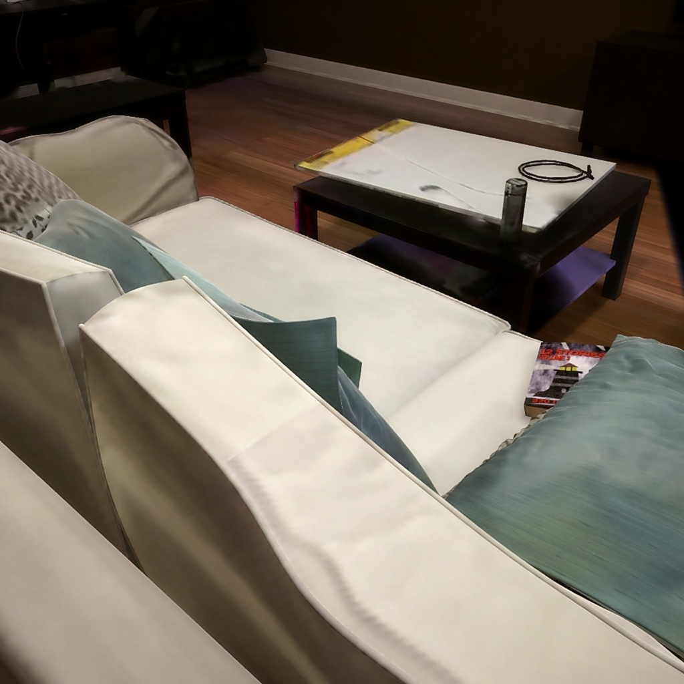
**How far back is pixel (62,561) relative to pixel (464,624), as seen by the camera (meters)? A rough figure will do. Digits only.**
0.09

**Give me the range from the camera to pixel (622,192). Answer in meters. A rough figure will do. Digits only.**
2.04

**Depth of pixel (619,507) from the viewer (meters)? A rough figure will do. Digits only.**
0.59

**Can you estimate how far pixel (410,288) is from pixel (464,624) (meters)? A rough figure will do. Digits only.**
1.07

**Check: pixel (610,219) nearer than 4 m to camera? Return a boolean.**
True

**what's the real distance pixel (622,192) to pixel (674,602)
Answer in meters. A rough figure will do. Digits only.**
1.73

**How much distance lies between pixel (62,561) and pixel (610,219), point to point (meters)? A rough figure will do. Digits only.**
1.84

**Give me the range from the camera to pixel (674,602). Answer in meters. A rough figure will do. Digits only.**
0.54

